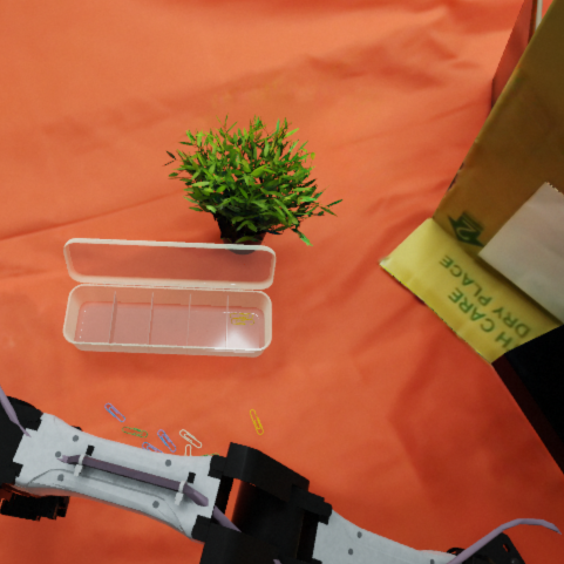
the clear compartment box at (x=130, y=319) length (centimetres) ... 28.7
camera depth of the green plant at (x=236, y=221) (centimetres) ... 82.5
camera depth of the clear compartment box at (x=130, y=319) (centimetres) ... 91.3
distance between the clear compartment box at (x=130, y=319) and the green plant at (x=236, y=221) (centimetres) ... 23.0
